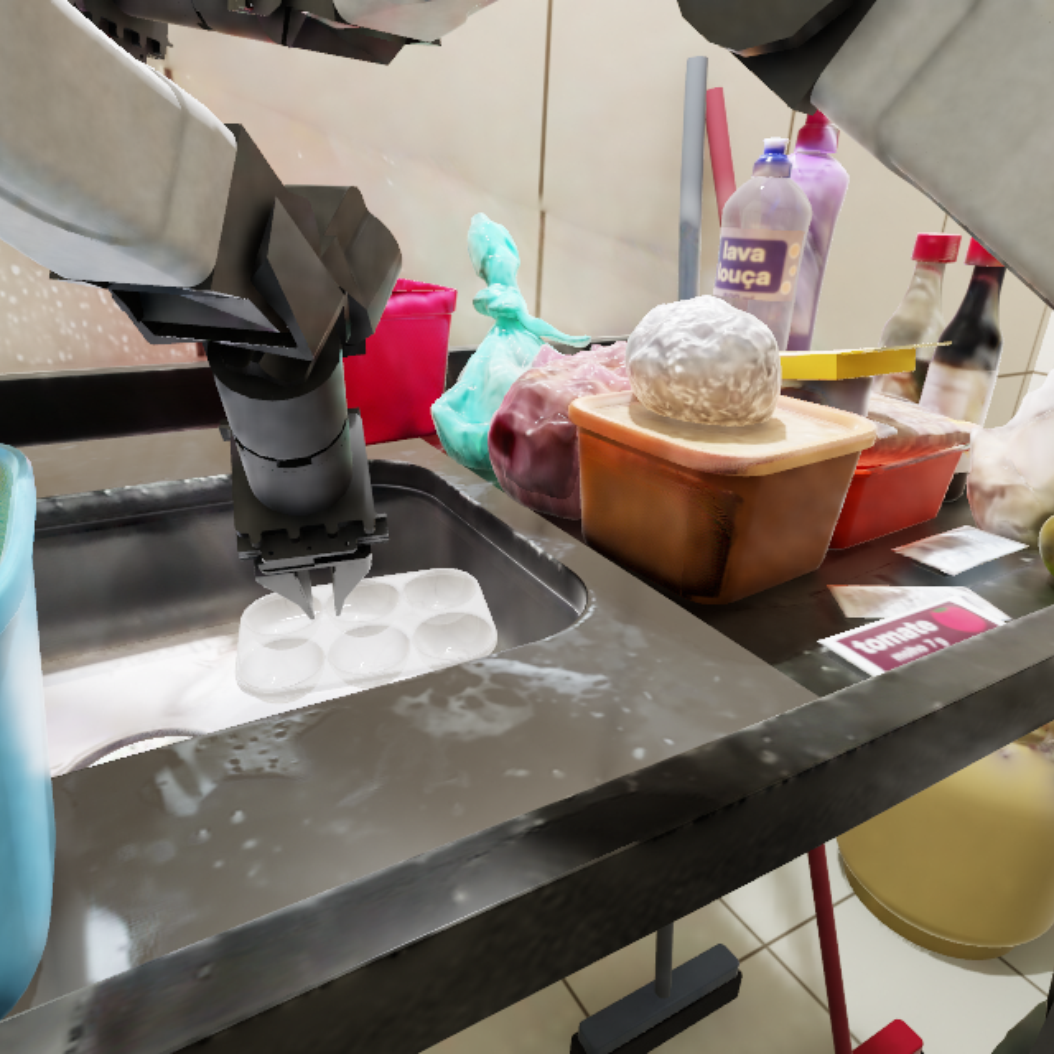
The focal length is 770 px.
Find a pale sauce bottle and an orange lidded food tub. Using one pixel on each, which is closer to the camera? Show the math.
Pale sauce bottle: at (923, 287), depth ≈ 54.4 cm
Orange lidded food tub: at (682, 542), depth ≈ 38.3 cm
Compare the depths: 38.3 < 54.4
Closer: orange lidded food tub
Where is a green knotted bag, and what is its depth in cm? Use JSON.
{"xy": [489, 251], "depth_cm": 65.4}
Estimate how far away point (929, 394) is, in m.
0.535
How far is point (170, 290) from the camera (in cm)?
27.5
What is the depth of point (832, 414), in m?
0.429
